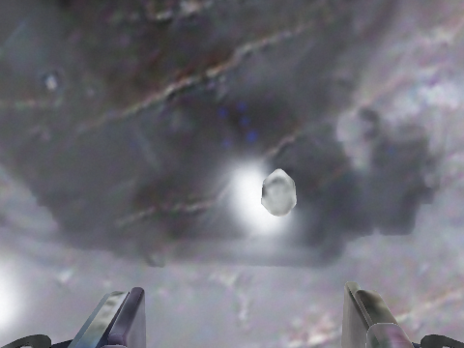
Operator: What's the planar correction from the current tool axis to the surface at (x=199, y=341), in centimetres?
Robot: 2.1 cm left, 3.7 cm down
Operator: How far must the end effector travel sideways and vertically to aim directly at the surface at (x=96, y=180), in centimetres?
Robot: 6.1 cm left, 3.6 cm up
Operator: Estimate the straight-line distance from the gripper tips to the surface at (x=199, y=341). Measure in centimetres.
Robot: 5.7 cm
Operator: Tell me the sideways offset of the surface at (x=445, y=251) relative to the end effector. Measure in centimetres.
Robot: 8.3 cm right
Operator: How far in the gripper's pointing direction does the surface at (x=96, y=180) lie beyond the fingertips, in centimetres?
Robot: 3.7 cm
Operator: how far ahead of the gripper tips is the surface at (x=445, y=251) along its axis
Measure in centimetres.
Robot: 3.8 cm
